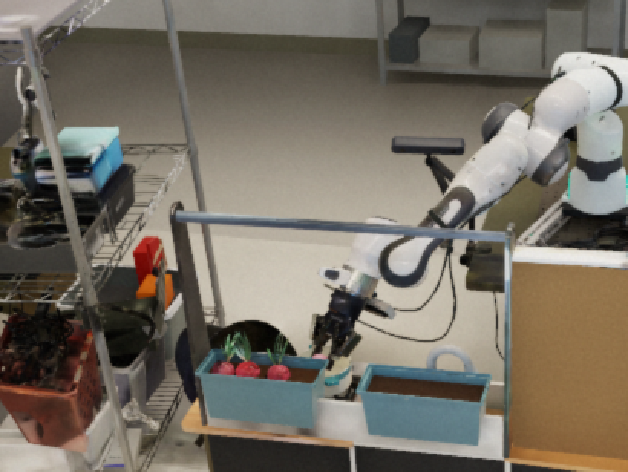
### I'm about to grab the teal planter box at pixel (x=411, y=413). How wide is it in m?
0.15 meters

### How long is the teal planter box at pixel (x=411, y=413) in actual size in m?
0.25 meters

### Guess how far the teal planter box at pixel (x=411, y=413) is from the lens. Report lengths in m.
2.24 meters

